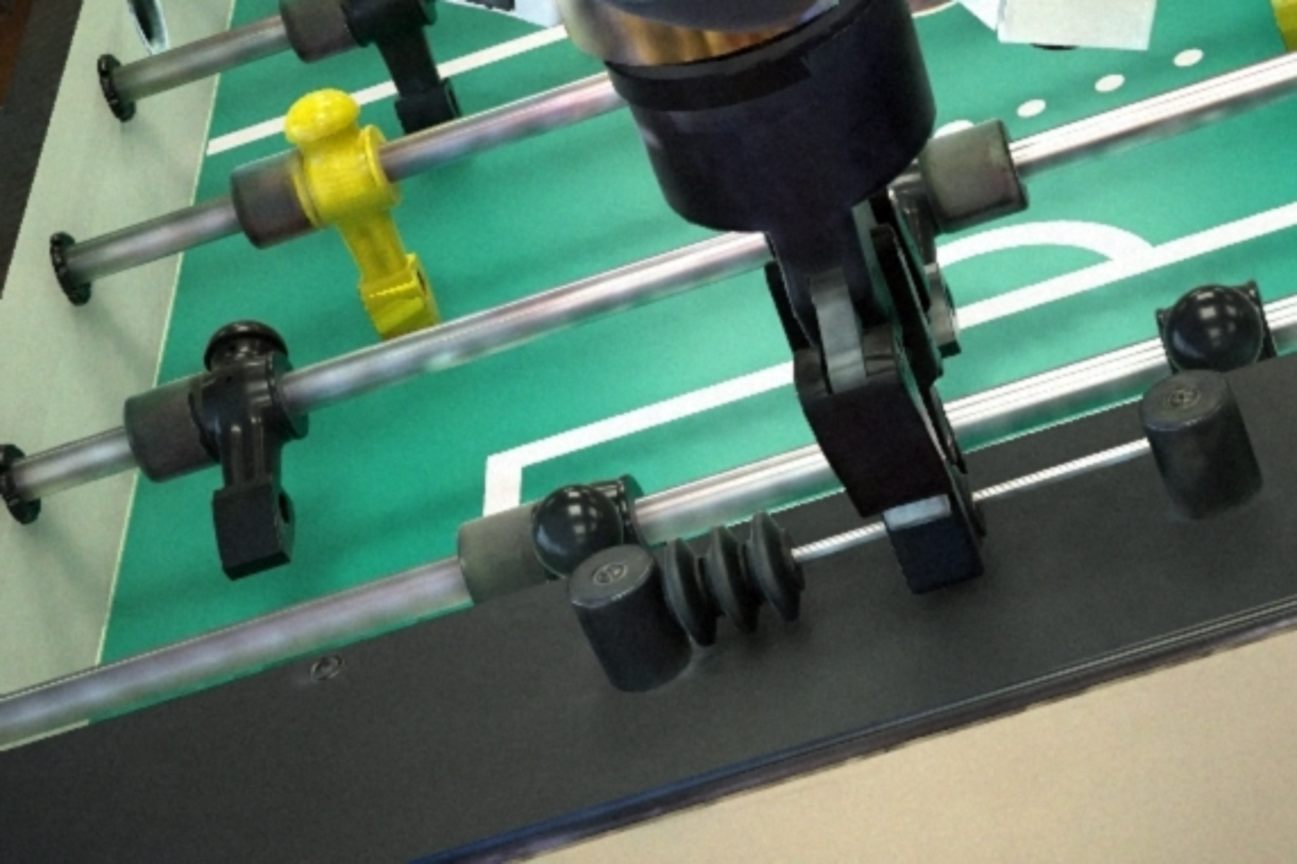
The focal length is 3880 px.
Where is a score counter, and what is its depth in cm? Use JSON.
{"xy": [1214, 463], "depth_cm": 104.5}
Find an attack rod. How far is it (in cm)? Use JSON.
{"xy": [277, 205], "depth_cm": 148.3}
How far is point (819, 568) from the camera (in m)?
1.099
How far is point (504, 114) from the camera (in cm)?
147.9
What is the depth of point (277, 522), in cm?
132.6
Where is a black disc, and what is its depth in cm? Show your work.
Pixel: (781, 583)
Edges: (757, 512), (793, 621)
Apparent size = √((793 - 757)² + (621 - 512)²) = 115 px
True size ≈ 3.1 cm
Distance = focal length · true size / apparent size = 3880 · 3.1 / 115 = 104.6 cm
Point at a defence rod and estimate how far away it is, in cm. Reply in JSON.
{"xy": [175, 427], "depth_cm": 136.0}
